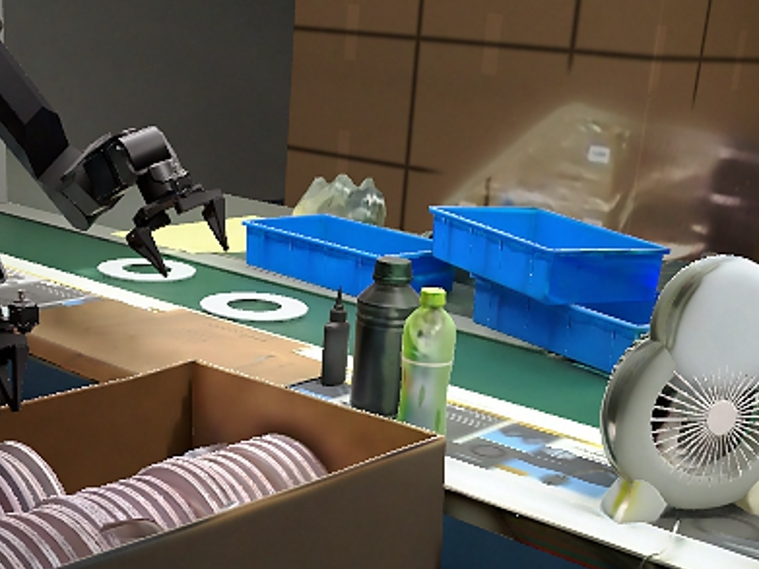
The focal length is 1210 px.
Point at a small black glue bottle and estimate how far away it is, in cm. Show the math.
Pixel: (336, 338)
Edge pixels: (332, 386), (337, 322)
Apparent size = √((337 - 332)² + (386 - 322)²) = 64 px
Real size ≈ 9.5 cm
Depth = focal length × real size / apparent size = 1210 × 9.5 / 64 = 179.6 cm
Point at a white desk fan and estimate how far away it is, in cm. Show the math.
Pixel: (701, 383)
Edge pixels: (705, 258), (705, 508)
Apparent size = 508 - 258 = 250 px
Real size ≈ 28.9 cm
Depth = focal length × real size / apparent size = 1210 × 28.9 / 250 = 139.9 cm
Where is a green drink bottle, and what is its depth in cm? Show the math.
Pixel: (437, 346)
Edge pixels: (401, 368), (450, 373)
Apparent size = √((450 - 401)² + (373 - 368)²) = 49 px
Real size ≈ 6.1 cm
Depth = focal length × real size / apparent size = 1210 × 6.1 / 49 = 150.6 cm
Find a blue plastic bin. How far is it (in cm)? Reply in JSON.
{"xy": [497, 243], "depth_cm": 206.6}
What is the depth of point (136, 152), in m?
1.738
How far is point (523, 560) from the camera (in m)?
3.114
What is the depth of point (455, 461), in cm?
152.1
